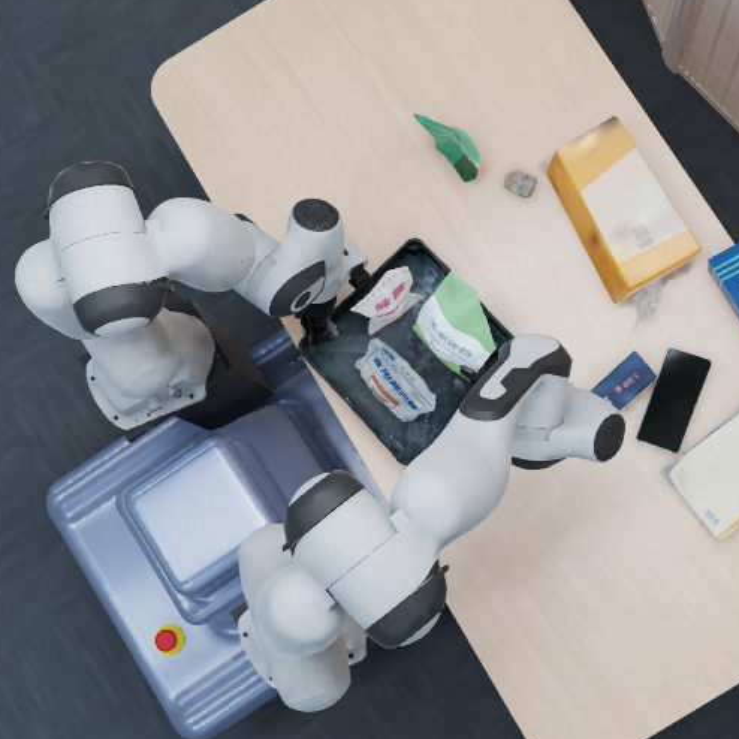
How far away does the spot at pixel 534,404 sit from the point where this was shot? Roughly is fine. 1.8 meters
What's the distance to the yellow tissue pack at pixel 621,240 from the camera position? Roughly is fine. 2.2 meters
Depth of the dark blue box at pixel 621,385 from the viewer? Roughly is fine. 2.2 meters
